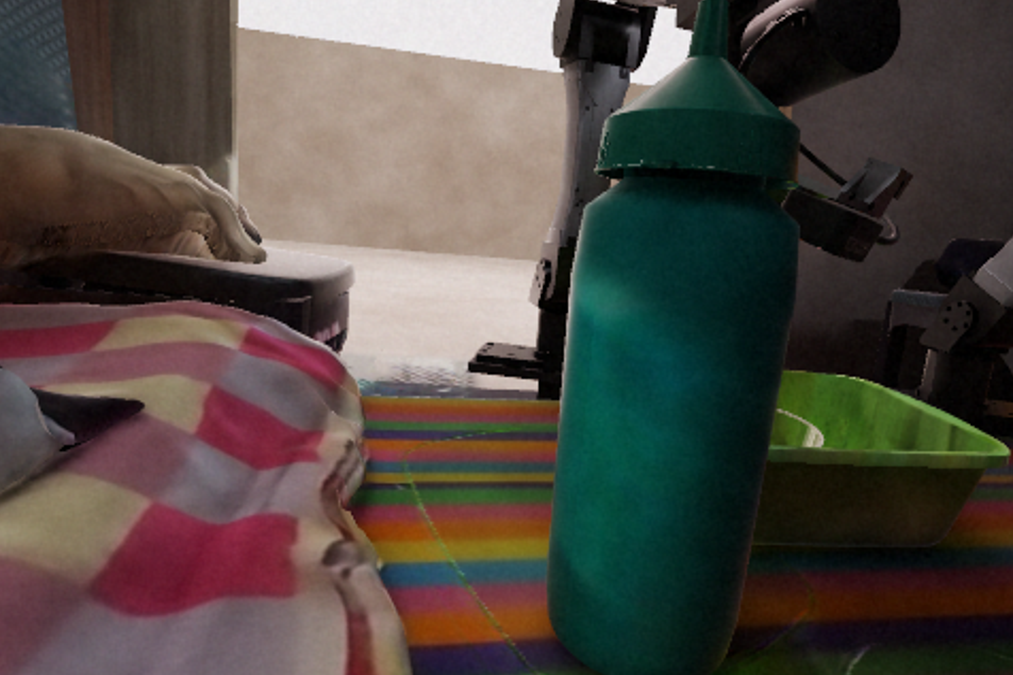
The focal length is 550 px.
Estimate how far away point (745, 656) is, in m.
0.259
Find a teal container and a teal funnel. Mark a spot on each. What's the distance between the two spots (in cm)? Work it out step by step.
Teal container: at (635, 360), depth: about 21.0 cm
Teal funnel: at (726, 116), depth: about 19.8 cm
Gap in the image plane: about 9.4 cm
Depth gap = 21.0 - 19.8 = 1.2 cm
Straight-line distance = sqrt(gap in the image plane^2 + depth gap^2) = sqrt(9.4^2 + 1.2^2) = 9.5 cm
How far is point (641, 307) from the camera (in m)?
0.207
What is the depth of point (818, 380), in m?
0.496
